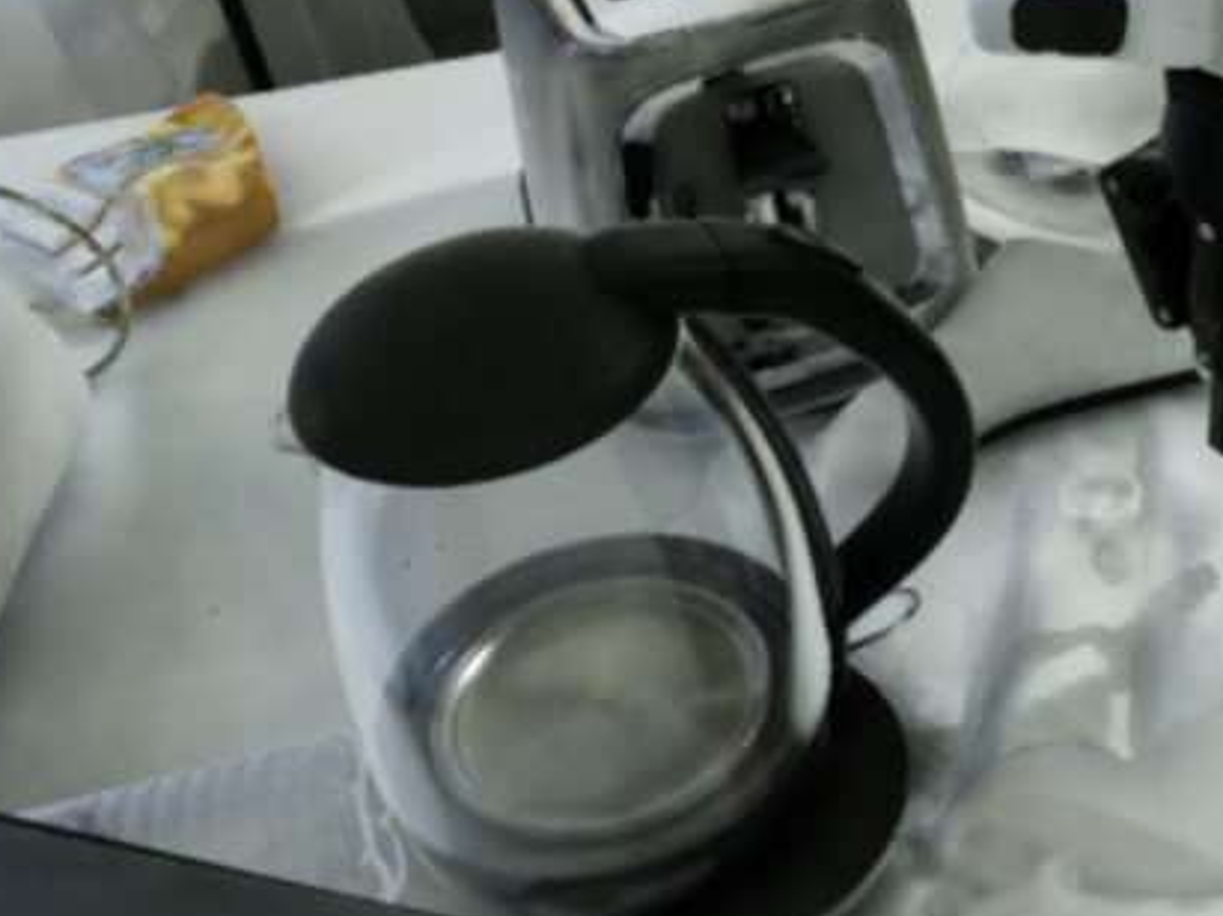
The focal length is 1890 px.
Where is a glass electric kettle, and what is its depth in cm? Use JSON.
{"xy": [668, 599], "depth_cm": 53.7}
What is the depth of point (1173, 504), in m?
0.704
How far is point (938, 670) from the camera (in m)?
0.685
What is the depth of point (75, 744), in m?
0.718
